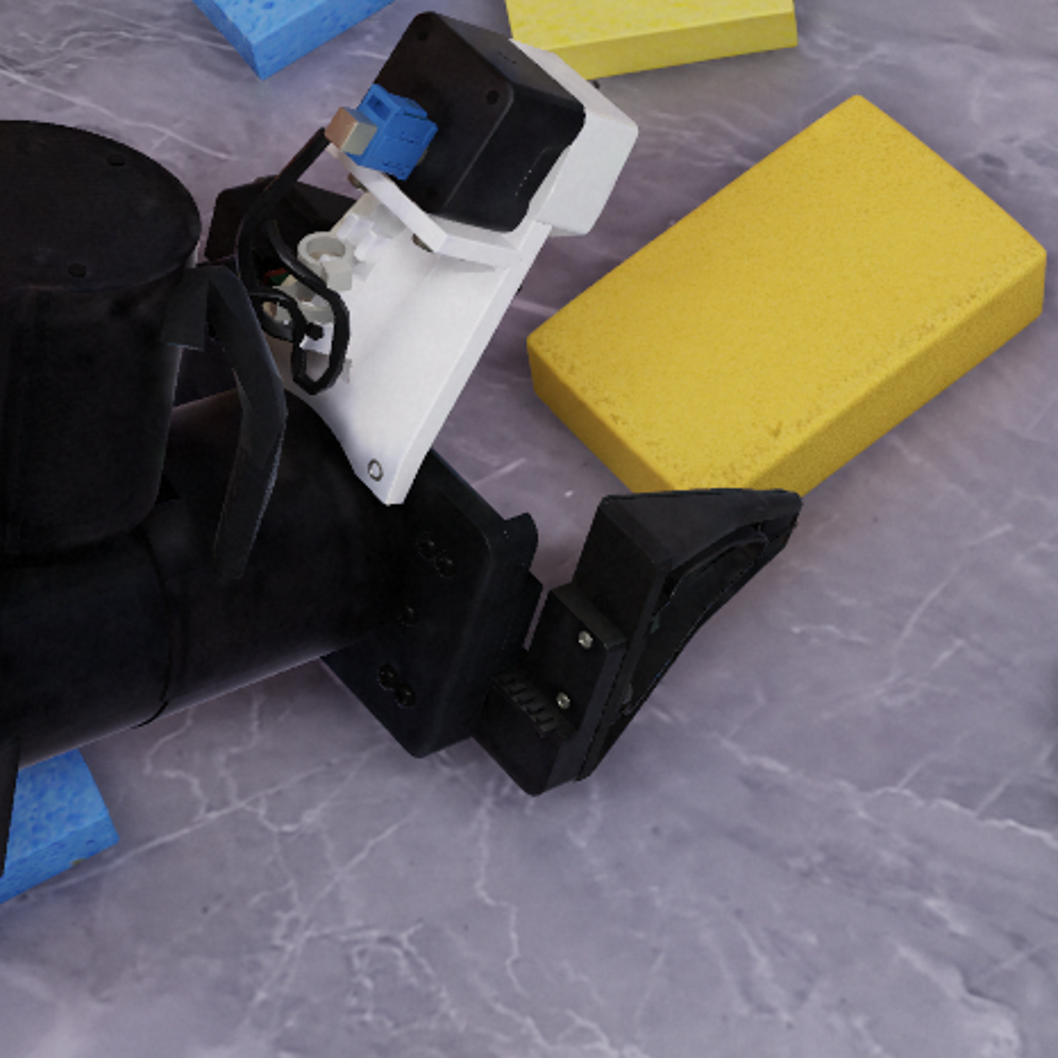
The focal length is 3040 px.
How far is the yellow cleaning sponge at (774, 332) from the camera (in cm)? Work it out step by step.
Physical size: about 11.4 cm
Edges: (601, 463), (972, 183)
Size in the image = sqrt((972 - 601)^2 + (463 - 183)^2) = 465 px
Distance = focal length * physical size / size in the image = 3040 * 11.4 / 465 = 74.5 cm
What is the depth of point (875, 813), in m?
0.68
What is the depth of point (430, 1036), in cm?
66.9
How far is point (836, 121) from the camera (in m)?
0.75
